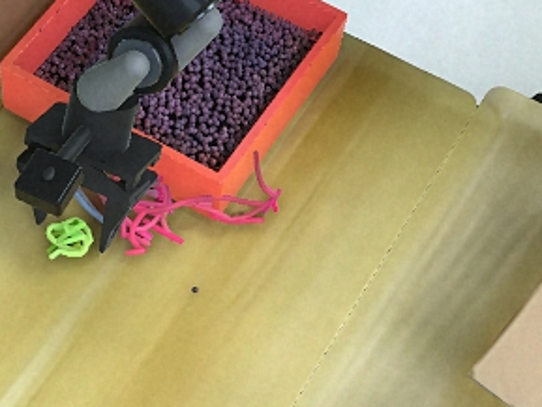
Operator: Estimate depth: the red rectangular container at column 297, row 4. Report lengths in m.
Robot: 1.57 m
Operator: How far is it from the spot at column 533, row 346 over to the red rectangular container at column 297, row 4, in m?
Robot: 0.49 m
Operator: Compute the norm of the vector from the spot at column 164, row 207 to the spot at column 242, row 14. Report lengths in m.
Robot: 0.25 m
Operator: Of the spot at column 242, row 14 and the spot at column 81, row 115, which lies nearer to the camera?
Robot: The spot at column 81, row 115
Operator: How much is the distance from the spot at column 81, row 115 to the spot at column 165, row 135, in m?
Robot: 0.17 m
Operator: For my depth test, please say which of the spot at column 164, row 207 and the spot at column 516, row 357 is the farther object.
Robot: The spot at column 164, row 207
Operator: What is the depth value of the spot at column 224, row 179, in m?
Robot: 1.43 m
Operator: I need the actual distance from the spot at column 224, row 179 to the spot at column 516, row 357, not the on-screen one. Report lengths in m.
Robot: 0.34 m
